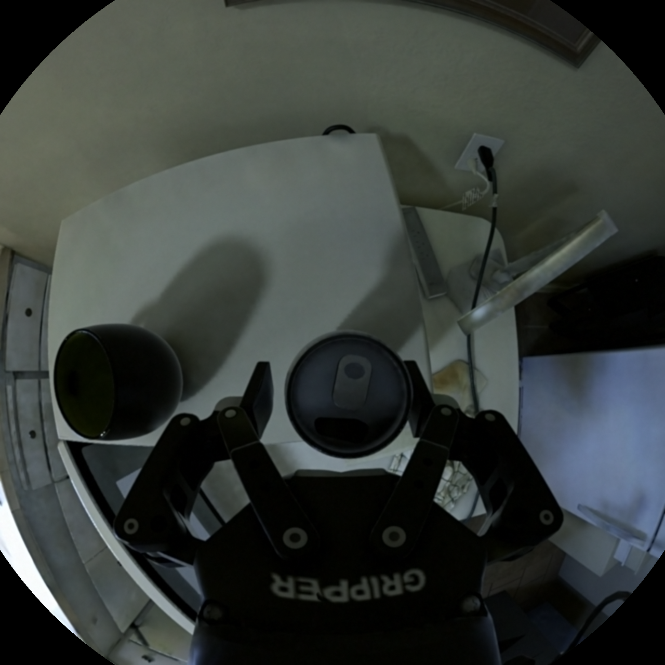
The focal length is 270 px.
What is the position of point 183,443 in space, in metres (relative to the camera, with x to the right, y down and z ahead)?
(-0.055, 0.041, 0.085)

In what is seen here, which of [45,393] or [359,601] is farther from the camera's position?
[45,393]

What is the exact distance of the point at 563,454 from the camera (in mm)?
846

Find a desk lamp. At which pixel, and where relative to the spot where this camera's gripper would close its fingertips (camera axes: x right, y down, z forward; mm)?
(570, 247), offset (331, -139, 117)

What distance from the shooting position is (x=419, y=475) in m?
0.070

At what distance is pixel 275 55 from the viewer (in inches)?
8.62

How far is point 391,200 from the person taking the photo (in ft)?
0.905

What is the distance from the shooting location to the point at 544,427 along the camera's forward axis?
39.98 inches

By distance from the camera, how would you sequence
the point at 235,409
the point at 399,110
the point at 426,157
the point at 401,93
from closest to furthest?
the point at 235,409, the point at 401,93, the point at 399,110, the point at 426,157

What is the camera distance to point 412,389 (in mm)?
109

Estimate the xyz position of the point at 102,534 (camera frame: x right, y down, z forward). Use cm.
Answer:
(-34.5, 30.3, 22.4)

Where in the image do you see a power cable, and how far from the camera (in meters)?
(482, 266), 0.450 meters

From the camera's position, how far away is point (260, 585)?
0.149ft

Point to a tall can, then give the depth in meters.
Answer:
(368, 412), 0.113 meters

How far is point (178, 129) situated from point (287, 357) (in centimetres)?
42.5

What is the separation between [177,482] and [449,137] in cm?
58.3

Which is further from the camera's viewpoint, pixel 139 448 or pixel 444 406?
pixel 139 448

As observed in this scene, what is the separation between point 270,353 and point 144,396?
12.6cm

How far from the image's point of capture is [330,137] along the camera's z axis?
28.4cm

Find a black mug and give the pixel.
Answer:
(135, 390)

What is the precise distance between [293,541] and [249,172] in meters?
0.340
